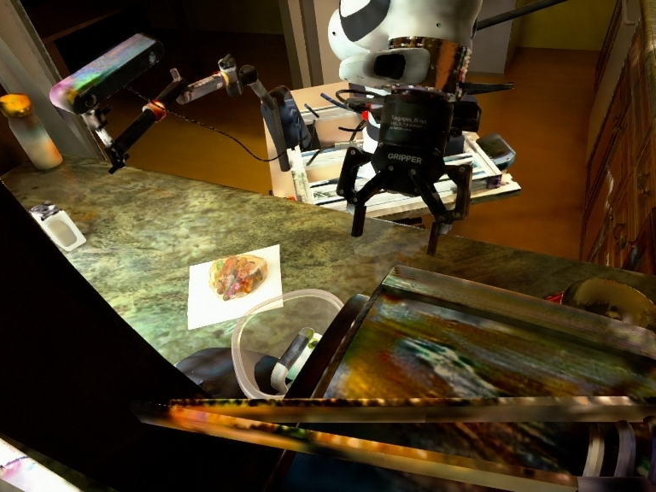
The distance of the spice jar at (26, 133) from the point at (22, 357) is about 113.1cm.
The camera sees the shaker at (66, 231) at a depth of 85.6cm.
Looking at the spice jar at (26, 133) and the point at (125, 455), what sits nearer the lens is the point at (125, 455).
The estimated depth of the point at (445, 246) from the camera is 76.9cm.
